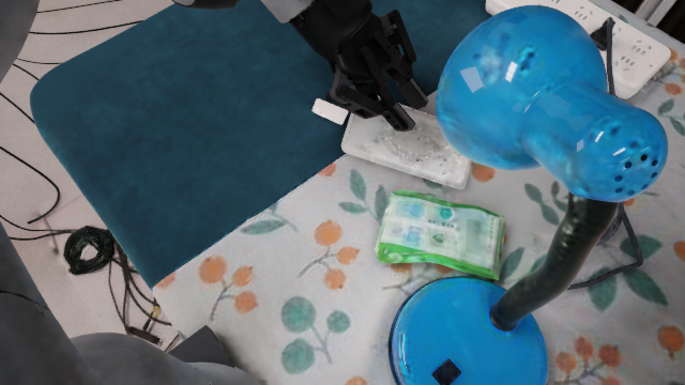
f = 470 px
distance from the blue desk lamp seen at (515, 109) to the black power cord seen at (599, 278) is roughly 11in
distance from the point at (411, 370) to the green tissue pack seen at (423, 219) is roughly 6in
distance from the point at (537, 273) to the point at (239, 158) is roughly 14in
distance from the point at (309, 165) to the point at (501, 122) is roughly 11in
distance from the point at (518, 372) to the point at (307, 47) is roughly 18in
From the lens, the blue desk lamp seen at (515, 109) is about 12in away.
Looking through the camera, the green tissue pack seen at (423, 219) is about 19in away.
